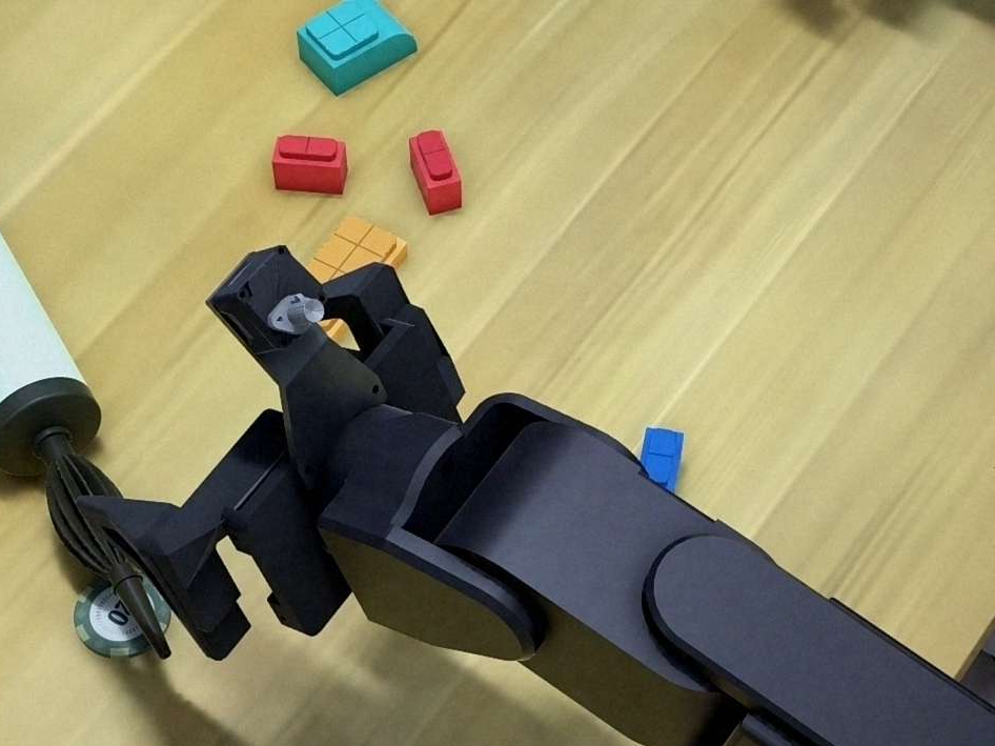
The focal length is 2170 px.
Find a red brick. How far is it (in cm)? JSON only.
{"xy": [434, 192], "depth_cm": 96.8}
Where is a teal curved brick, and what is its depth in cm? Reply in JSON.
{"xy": [350, 52], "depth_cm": 101.0}
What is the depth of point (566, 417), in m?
0.72
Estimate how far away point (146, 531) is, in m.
0.74
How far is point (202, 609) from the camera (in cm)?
75.9
